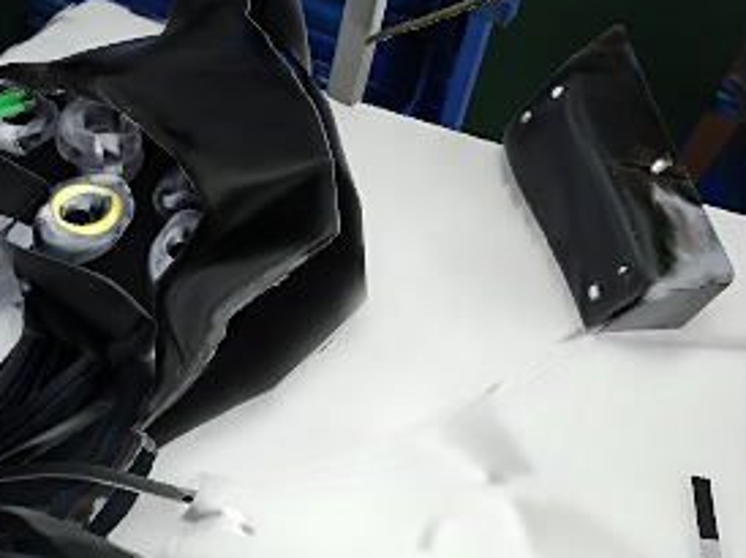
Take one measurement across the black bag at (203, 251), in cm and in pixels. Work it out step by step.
Physical size ~ 35.7 cm
Edge pixels: (104, 46), (272, 394)
Size in the image = sqrt((272 - 104)**2 + (394 - 46)**2) = 386 px
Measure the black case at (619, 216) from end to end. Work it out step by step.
Physical size ~ 30.5 cm
Edge pixels: (554, 74), (672, 329)
Size in the image = sqrt((672 - 554)**2 + (329 - 74)**2) = 281 px
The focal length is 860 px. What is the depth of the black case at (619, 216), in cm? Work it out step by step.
Distance from the camera = focal length * physical size / size in the image = 860 * 30.5 / 281 = 93.3 cm
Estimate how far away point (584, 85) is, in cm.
93.8
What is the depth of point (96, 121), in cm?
88.9
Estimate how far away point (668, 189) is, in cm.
88.8
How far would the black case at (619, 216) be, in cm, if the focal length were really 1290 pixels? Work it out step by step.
Distance from the camera = focal length * physical size / size in the image = 1290 * 30.5 / 281 = 140.0 cm
